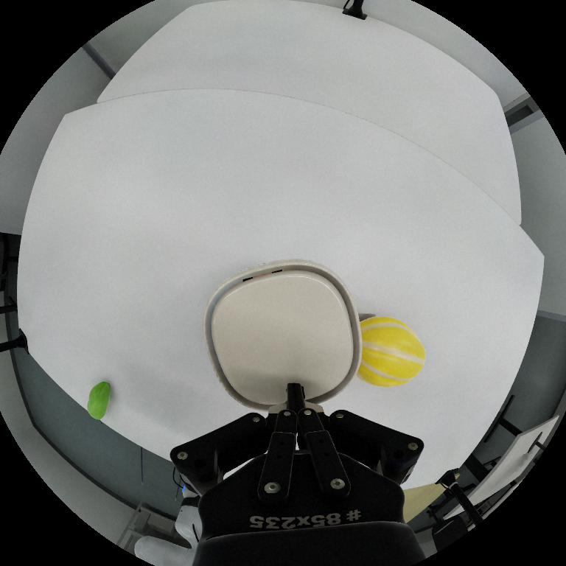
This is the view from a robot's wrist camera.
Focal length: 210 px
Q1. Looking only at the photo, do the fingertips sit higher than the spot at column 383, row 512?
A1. yep

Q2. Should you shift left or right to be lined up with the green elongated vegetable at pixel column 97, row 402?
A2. left

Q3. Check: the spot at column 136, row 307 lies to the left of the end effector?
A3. yep

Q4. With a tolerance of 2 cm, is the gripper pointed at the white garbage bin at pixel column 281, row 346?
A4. nope

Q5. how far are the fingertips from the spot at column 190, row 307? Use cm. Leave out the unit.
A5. 21.6

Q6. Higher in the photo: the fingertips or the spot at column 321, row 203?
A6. the spot at column 321, row 203

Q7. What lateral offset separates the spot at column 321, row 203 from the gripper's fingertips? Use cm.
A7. 4.8 right

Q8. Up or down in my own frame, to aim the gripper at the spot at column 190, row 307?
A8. up

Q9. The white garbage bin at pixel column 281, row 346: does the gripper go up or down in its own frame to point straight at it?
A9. up

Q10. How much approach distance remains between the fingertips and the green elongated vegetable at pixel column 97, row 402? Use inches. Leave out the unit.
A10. 4.3

